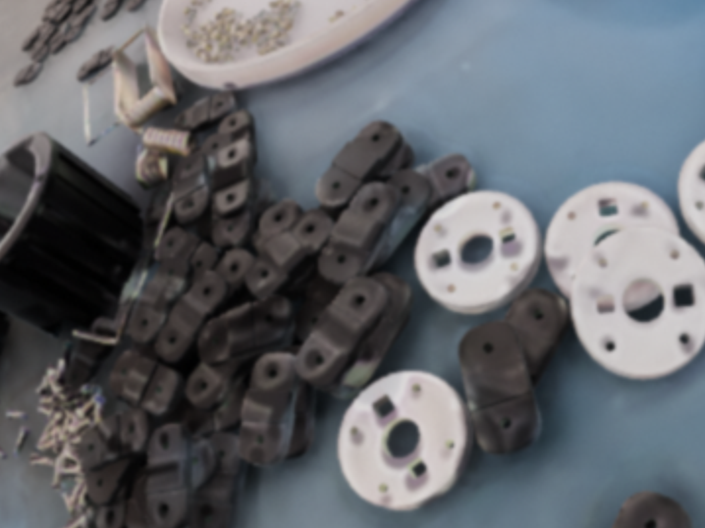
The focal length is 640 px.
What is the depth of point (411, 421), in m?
0.114
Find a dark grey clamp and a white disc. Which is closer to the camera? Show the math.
Dark grey clamp: pixel (354, 171), depth ≈ 13.8 cm
White disc: pixel (358, 448), depth ≈ 11.5 cm
Comparison: 11.5 < 13.8
Answer: white disc
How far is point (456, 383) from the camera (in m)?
0.113
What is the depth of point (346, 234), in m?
0.131
